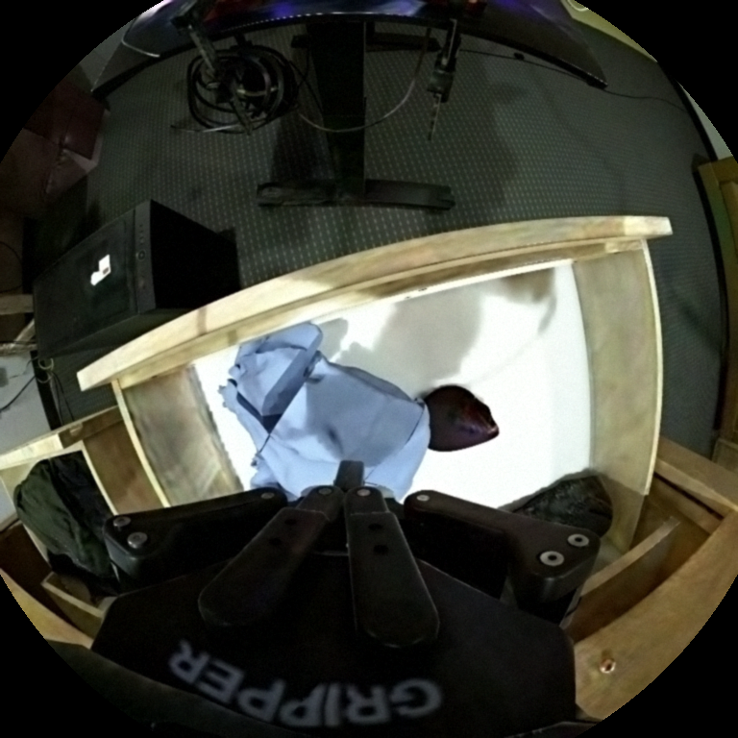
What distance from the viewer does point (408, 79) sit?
728 mm

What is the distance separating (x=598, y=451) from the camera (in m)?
0.365

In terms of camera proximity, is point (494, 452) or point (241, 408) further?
point (494, 452)

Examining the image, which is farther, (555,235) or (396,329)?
(396,329)

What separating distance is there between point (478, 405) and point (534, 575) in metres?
0.303

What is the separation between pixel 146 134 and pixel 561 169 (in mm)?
1800

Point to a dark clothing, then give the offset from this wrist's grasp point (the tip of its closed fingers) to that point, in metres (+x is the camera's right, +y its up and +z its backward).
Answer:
(448, 421), offset (0.099, -0.007, -0.192)

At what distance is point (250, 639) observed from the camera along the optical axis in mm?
27

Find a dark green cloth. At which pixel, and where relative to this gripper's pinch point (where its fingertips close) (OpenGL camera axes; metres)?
(100,558), offset (-0.495, -0.301, -0.157)

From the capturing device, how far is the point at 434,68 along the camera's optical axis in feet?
0.566

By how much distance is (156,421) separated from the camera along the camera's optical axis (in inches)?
10.22

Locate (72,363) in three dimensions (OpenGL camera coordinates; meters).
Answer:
(-1.448, 0.026, -0.891)

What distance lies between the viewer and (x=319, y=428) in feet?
0.724

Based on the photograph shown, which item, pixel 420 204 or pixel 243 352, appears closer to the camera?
pixel 243 352

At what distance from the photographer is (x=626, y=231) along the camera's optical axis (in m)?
0.161

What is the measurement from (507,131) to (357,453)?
1261 mm

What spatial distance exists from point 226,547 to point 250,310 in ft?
0.454

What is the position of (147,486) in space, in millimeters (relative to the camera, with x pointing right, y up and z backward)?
(-321, -171, -312)

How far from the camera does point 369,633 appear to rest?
0.027m
